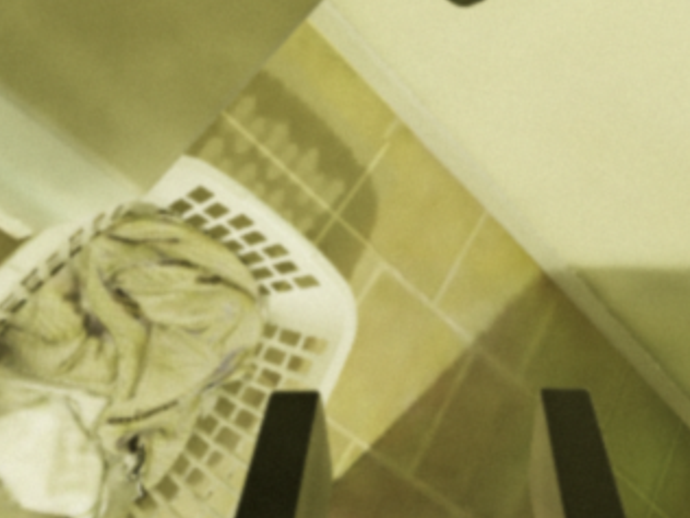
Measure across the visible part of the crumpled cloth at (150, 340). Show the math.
True size ≈ 25.0 cm
Endpoints: (87, 291), (220, 394)
Size in pixels = √((220 − 87)² + (394 − 291)²) = 168 px
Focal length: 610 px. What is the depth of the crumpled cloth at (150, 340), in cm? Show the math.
Distance from the camera = focal length × true size ÷ size in pixels = 610 × 25.0 ÷ 168 = 90.8 cm
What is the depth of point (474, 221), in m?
1.359
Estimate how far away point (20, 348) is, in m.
0.784
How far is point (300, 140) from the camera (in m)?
1.122
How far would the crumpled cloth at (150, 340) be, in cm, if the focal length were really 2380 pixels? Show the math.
Distance from the camera = focal length × true size ÷ size in pixels = 2380 × 25.0 ÷ 168 = 354.2 cm
